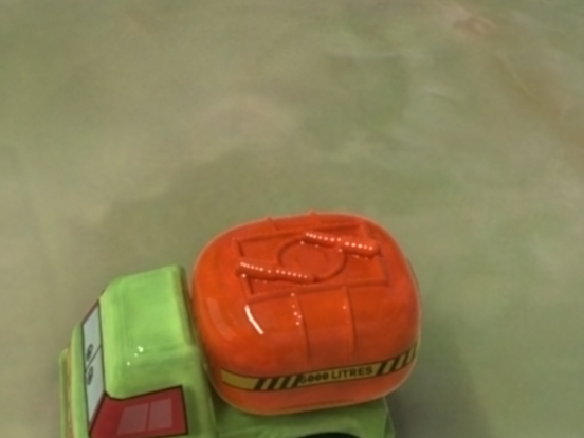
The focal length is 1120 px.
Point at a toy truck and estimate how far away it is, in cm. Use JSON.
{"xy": [183, 427], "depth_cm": 14.6}
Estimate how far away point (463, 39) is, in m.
0.262
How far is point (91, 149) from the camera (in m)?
0.227
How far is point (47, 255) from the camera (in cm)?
20.1
